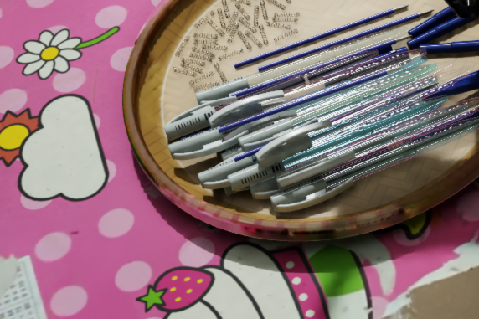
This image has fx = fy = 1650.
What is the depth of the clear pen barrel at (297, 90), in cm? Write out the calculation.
True size ≈ 14.3 cm
Edges: (208, 120), (426, 48)
Size in the image = sqrt((426 - 208)^2 + (120 - 48)^2) = 230 px
Distance = focal length * true size / size in the image = 1650 * 14.3 / 230 = 102.6 cm
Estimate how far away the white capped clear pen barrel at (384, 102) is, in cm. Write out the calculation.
True size ≈ 14.3 cm
Edges: (256, 159), (471, 65)
Size in the image = sqrt((471 - 256)^2 + (159 - 65)^2) = 235 px
Distance = focal length * true size / size in the image = 1650 * 14.3 / 235 = 100.4 cm
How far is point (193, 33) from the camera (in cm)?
109.6
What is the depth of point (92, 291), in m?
0.973
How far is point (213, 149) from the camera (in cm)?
100.8
